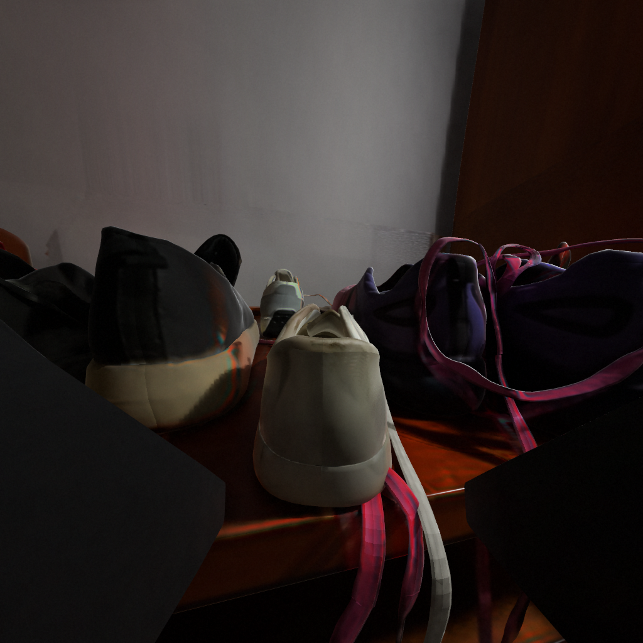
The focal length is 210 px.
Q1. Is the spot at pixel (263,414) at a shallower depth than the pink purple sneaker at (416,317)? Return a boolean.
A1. true

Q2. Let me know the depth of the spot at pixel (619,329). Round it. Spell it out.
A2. twelve centimetres

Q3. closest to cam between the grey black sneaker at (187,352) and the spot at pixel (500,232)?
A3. the grey black sneaker at (187,352)

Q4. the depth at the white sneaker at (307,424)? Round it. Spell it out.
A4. seven centimetres

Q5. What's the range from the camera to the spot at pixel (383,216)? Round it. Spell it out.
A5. sixty-two centimetres

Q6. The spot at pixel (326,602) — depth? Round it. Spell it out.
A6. sixteen centimetres

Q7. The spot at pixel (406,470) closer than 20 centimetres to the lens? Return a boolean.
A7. true

